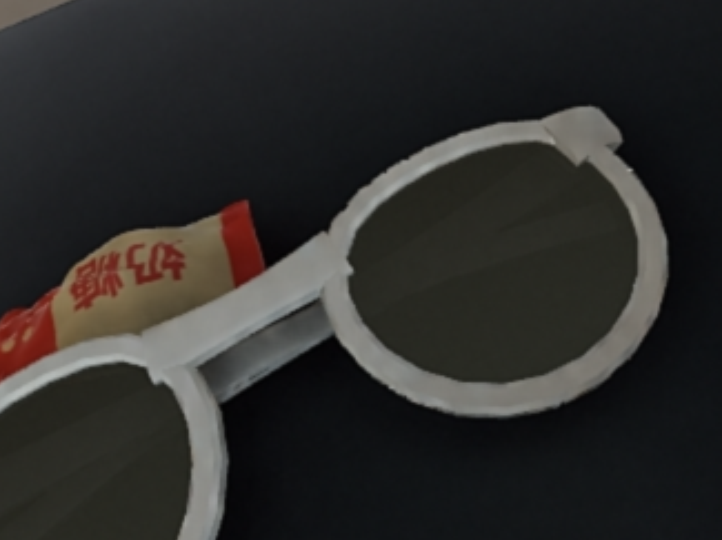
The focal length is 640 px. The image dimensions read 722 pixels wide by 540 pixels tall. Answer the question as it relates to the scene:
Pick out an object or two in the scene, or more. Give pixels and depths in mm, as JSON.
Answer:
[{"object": "white sunglasses", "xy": [469, 285], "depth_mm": 82}]

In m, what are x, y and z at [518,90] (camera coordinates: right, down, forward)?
(0.032, -0.037, 0.125)

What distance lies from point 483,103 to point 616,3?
41mm

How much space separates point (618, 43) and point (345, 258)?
7.9cm

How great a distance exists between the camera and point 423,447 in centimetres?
8.4

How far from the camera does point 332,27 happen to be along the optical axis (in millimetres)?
171

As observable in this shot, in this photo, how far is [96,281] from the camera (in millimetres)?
101

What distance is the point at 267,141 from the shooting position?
0.14 metres

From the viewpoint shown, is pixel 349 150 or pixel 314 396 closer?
pixel 314 396

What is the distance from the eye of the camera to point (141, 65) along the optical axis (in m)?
0.20

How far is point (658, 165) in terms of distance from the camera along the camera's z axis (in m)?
0.10

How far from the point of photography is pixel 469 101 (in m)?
0.13

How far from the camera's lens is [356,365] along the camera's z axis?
9.6 centimetres

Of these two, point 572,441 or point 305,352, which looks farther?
point 305,352

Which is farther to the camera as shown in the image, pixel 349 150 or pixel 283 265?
pixel 349 150

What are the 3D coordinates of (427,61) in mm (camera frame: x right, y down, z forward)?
(16, -49, 143)

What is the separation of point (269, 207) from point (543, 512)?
0.08 meters

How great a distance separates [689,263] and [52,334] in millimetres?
94
